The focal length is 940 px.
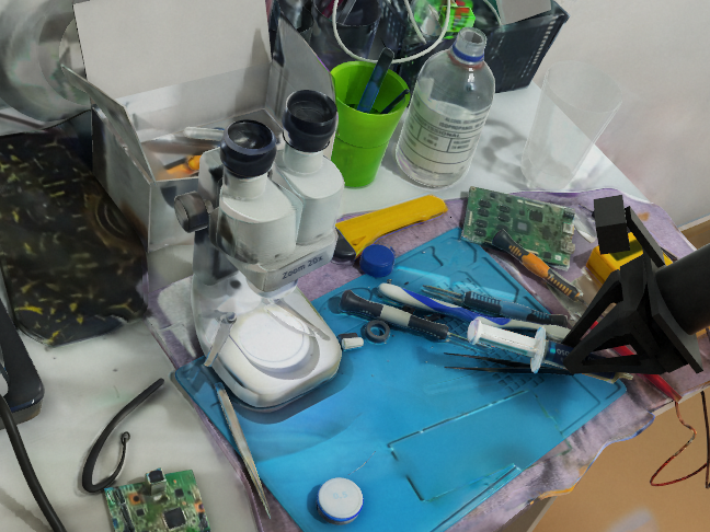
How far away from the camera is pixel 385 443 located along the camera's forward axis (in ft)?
2.446

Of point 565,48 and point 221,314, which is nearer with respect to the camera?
point 221,314

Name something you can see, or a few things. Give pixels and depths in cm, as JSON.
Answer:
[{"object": "purple cloth", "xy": [554, 478], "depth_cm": 75.3}, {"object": "syringe", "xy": [554, 355], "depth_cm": 75.8}, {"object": "white stereo microscope", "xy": [261, 211], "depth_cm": 62.9}, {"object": "patterned pouch", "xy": [53, 263], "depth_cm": 80.4}]

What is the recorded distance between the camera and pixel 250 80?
0.918 m

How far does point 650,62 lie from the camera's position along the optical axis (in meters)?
1.524

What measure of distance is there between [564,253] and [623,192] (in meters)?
0.143

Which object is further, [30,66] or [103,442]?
[30,66]

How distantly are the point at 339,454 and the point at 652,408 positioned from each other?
298 mm

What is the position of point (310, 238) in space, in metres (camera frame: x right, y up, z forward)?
(-0.031, 0.020, 0.676)

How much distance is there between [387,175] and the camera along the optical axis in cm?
96.7

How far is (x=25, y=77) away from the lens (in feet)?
2.865

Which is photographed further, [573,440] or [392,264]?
[392,264]

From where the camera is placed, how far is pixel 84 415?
2.375 ft

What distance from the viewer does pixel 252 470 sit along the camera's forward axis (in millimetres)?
703

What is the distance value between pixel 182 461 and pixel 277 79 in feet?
1.275

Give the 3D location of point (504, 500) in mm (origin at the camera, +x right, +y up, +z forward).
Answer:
(118, -186, 731)

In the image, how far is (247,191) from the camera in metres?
0.627

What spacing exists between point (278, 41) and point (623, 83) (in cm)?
82.5
